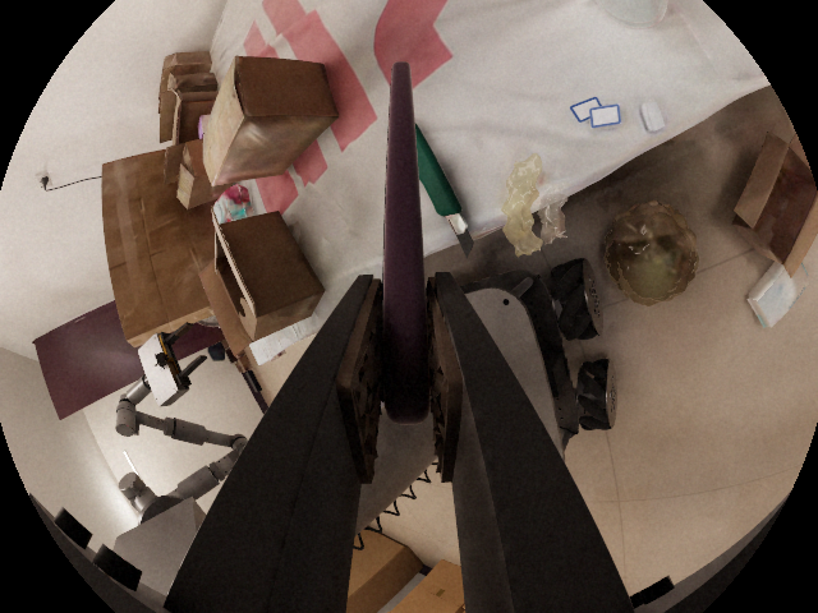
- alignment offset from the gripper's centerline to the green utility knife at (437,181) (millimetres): right by 30, up by 42
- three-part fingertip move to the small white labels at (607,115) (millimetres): right by 161, up by 113, forward by 136
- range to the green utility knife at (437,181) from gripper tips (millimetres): 239
